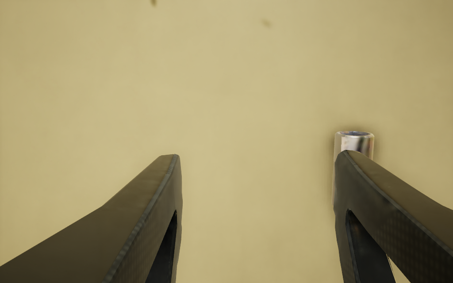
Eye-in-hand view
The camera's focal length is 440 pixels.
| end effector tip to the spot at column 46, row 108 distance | 4 inches. |
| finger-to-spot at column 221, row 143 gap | 2 inches. |
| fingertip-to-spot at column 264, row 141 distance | 2 inches. |
